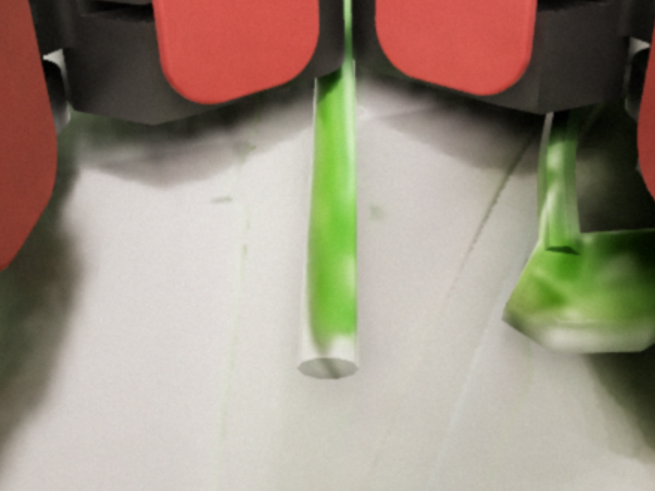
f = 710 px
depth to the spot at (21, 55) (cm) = 8.2
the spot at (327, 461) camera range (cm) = 9.5
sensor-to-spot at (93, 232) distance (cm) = 12.1
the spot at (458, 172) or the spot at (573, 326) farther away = spot at (458, 172)
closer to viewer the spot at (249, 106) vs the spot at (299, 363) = spot at (299, 363)
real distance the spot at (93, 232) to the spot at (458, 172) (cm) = 6.4
